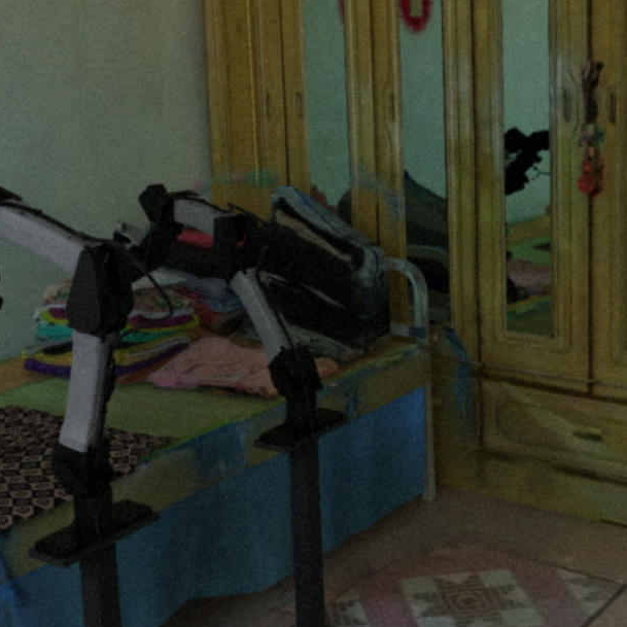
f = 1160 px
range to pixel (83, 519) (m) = 1.84
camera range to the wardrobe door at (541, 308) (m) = 2.87
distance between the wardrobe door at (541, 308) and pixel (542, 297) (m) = 0.03
